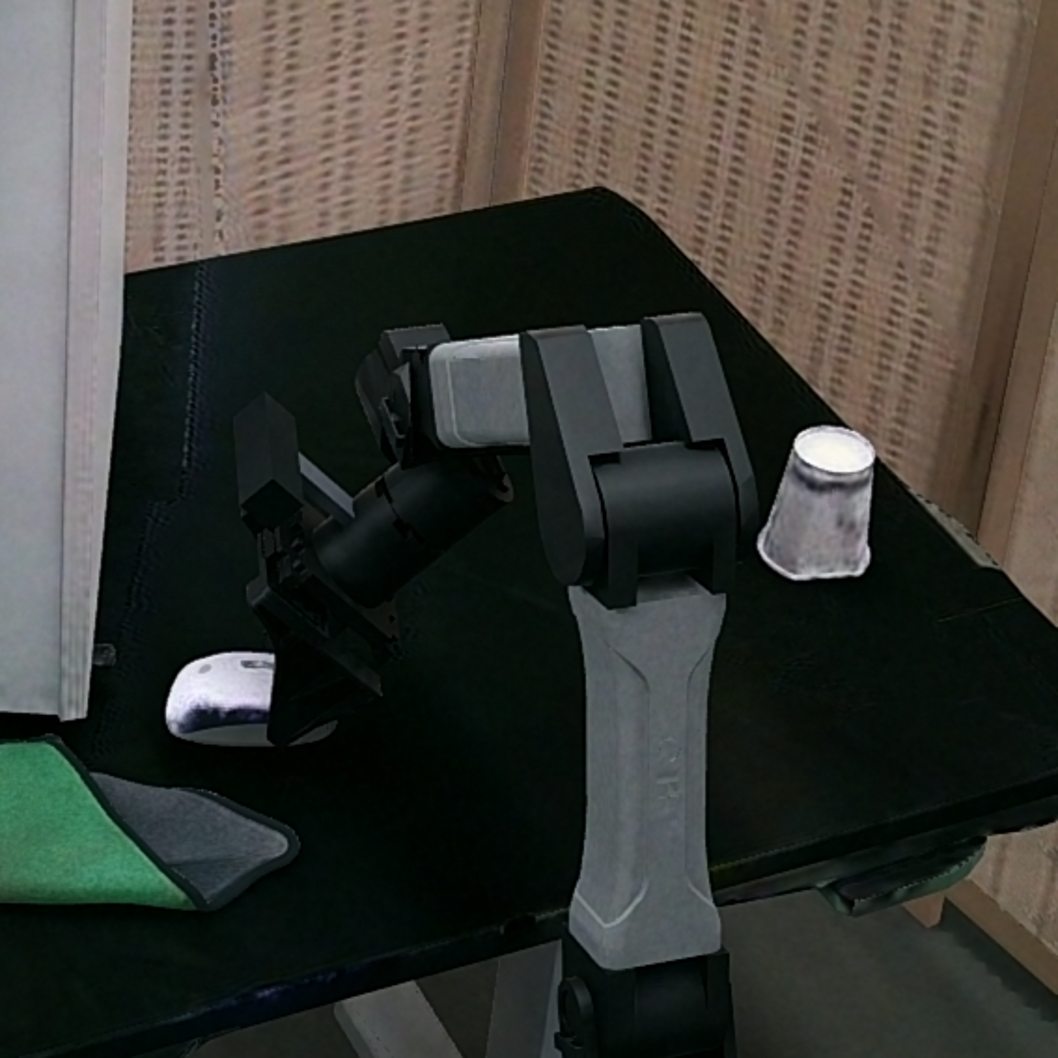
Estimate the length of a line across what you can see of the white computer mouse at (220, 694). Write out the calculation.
Physical size ≈ 5.4 cm
Endpoints: (220, 655), (220, 745)
Size in the image = 745 − 655 = 90 px
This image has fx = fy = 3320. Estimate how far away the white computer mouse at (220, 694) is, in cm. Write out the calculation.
Depth = focal length × physical size ÷ size in the image = 3320 × 5.4 ÷ 90 = 199.2 cm
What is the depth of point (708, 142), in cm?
274.9
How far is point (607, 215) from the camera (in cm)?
249.1
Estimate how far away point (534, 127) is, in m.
2.848
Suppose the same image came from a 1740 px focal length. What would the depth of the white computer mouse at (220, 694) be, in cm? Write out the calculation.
Depth = focal length × physical size ÷ size in the image = 1740 × 5.4 ÷ 90 = 104.4 cm
